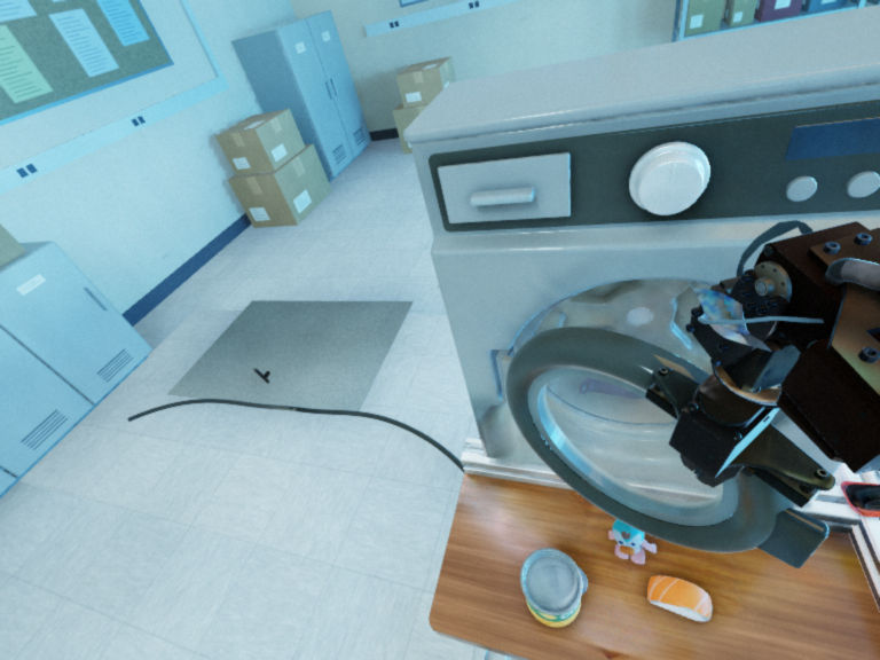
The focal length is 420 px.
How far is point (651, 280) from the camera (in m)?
0.467
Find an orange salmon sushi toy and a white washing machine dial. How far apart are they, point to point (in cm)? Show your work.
Orange salmon sushi toy: pixel (661, 589), depth ≈ 46.2 cm
White washing machine dial: pixel (673, 178), depth ≈ 28.1 cm
Offset in the image plane ≈ 39.3 cm
Depth offset = 46.2 - 28.1 = 18.1 cm
Distance = √(offset in the image plane² + depth offset²) = √(39.3² + 18.1²) = 43.3 cm
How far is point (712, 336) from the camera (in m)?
0.210
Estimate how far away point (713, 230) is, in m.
0.313
